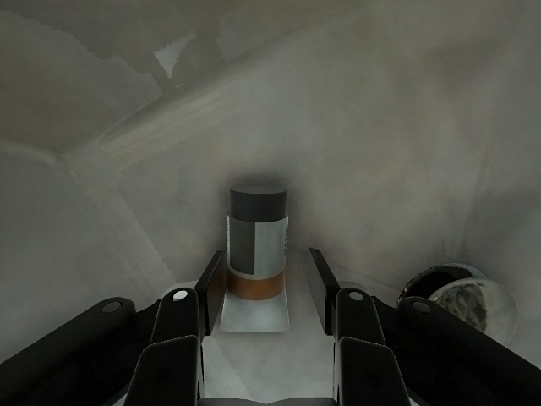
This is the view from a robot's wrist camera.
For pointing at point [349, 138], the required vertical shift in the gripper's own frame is up.
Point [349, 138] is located 0.084 m from the end effector's fingertips.
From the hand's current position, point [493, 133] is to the right.
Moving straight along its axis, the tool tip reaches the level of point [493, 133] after 0.011 m.
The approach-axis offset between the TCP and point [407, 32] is 0.005 m.
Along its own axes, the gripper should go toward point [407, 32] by 0.068 m to the right and 0.120 m up.
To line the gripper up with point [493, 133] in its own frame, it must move 0.075 m up.
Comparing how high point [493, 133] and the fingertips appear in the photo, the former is higher.
